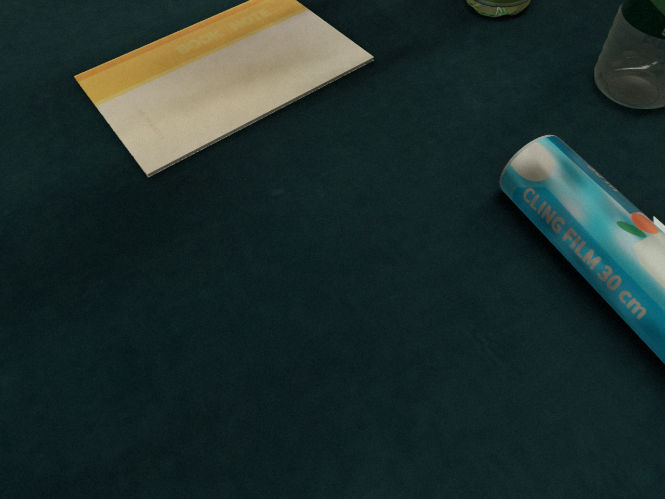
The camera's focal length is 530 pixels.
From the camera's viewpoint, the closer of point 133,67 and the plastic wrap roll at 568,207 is the plastic wrap roll at 568,207.
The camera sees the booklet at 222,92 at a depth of 43.6 centimetres.
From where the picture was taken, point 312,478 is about 26.6 centimetres away.
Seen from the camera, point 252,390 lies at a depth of 29.4 centimetres.
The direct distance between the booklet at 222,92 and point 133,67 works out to 9.1 centimetres.
